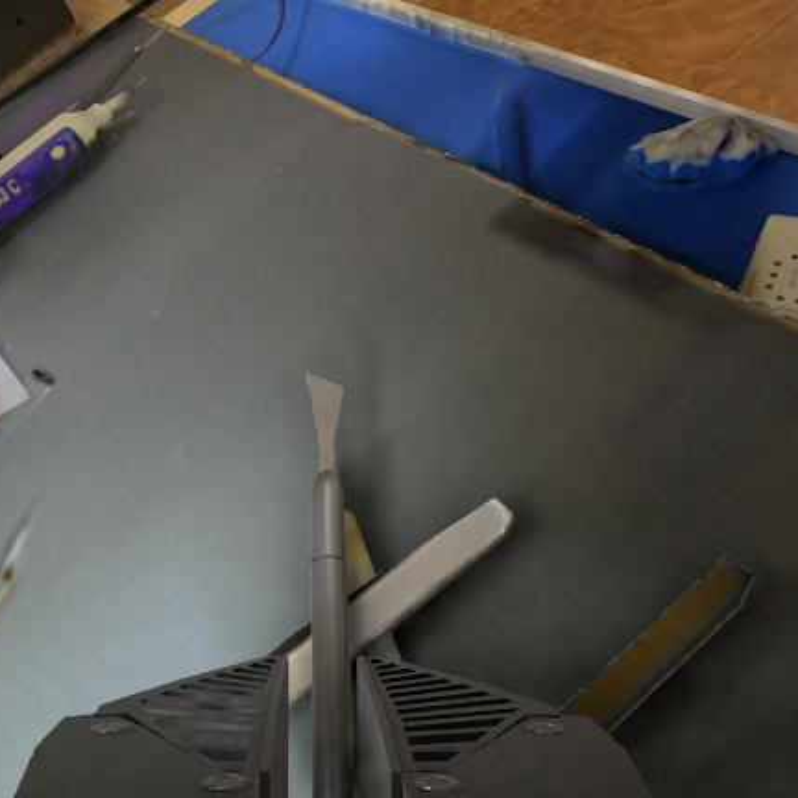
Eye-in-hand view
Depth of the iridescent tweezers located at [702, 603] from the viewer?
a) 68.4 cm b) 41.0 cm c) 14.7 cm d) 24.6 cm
c)
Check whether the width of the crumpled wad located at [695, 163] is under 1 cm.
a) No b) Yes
a)
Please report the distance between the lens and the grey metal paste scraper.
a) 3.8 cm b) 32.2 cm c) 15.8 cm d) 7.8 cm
c)
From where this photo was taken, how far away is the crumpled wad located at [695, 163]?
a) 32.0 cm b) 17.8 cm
a)
